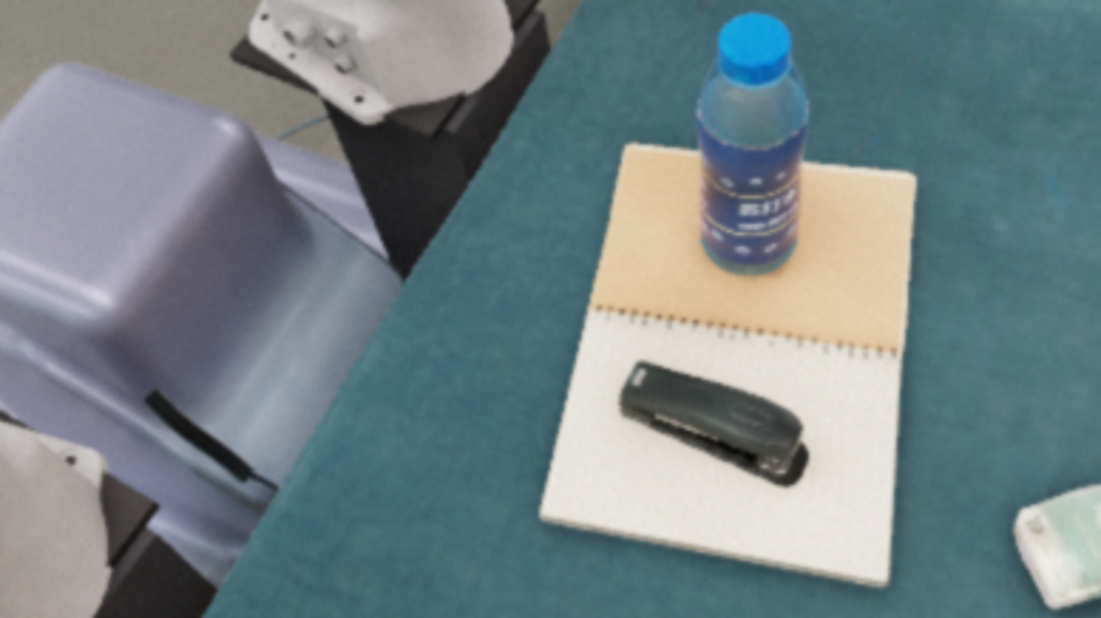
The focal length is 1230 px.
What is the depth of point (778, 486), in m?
0.760
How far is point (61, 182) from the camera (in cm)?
93.2
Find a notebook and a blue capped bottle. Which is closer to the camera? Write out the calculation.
Notebook: at (832, 284), depth ≈ 84.2 cm
Blue capped bottle: at (739, 180), depth ≈ 75.6 cm
Compare the depths: 75.6 < 84.2
Answer: blue capped bottle
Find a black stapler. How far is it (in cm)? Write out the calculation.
Position in the image: (725, 415)
Opposite edges: (628, 377), (808, 458)
Size in the image = √((808 − 628)² + (458 − 377)²) = 197 px
True size ≈ 12.2 cm
Depth = focal length × true size ÷ size in the image = 1230 × 12.2 ÷ 197 = 76.2 cm
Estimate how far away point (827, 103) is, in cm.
93.7
